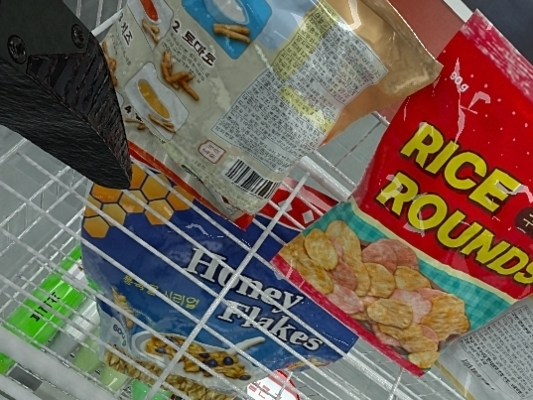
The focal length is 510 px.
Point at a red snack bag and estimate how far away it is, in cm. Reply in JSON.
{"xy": [498, 172], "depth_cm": 31.2}
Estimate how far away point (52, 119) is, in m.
0.13
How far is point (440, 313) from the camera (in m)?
0.37
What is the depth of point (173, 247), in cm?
42.1
